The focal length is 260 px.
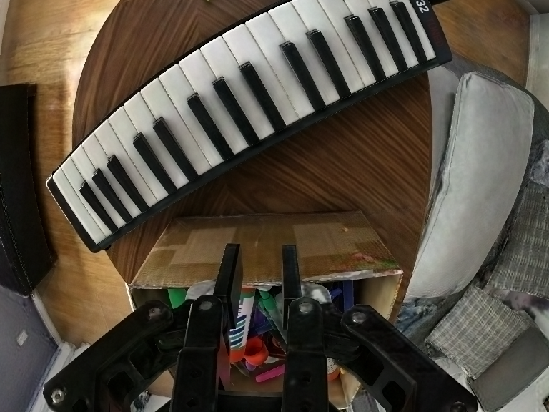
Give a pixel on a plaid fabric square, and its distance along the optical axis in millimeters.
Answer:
(471,337), 929 millimeters

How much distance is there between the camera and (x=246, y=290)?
20.6 centimetres

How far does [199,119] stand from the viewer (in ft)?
0.575

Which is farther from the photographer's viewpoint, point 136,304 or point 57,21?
point 57,21

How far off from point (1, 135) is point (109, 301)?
1332mm

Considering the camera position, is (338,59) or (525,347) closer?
(338,59)

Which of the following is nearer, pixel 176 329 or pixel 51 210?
pixel 176 329

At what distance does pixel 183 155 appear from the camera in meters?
0.187

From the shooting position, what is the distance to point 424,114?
22.2 centimetres

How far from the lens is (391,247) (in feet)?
0.923

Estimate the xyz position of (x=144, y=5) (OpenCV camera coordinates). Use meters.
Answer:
(-0.122, -0.187, 0.169)

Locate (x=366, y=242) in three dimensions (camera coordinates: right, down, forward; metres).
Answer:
(0.074, 0.029, 0.199)

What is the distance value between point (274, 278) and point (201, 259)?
2.36 inches

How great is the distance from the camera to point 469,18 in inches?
35.68

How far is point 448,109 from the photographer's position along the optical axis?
521mm

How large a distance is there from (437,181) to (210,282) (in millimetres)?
694

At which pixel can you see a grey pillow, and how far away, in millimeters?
[470,233], 548 millimeters

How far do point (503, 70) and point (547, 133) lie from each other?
58.0 cm

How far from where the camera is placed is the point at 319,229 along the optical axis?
0.224 meters
